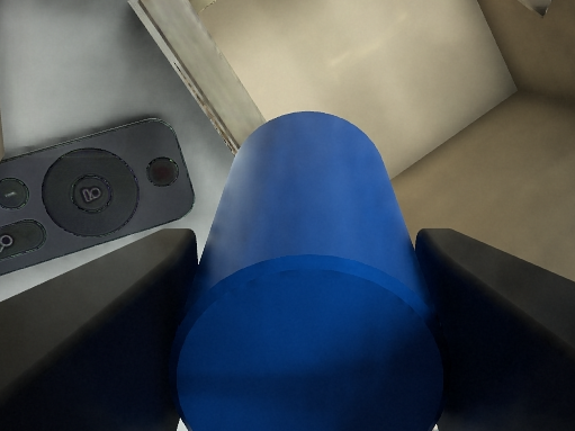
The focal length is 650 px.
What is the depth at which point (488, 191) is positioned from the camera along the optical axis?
25.1 cm

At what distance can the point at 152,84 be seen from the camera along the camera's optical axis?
27.3cm

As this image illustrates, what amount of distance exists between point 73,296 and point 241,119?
0.304 ft

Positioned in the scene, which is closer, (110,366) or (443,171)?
(110,366)

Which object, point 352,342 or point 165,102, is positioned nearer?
point 352,342

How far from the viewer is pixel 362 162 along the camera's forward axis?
0.094 metres

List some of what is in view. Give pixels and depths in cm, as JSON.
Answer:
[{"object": "blue cylinder", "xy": [292, 301], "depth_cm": 6.2}]

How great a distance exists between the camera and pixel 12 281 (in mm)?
284

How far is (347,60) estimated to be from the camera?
28.4 centimetres

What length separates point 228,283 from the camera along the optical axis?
0.062 meters

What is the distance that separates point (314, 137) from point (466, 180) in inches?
7.25

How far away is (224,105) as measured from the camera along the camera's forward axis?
0.141 meters

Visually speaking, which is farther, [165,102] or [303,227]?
[165,102]

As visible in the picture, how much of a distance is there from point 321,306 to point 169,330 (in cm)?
1.6

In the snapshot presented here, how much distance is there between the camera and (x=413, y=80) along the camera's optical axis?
294 millimetres

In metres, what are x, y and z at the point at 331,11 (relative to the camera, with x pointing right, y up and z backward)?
(0.019, 0.087, -0.276)

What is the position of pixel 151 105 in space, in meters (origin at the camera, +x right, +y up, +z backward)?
(-0.058, 0.047, -0.275)
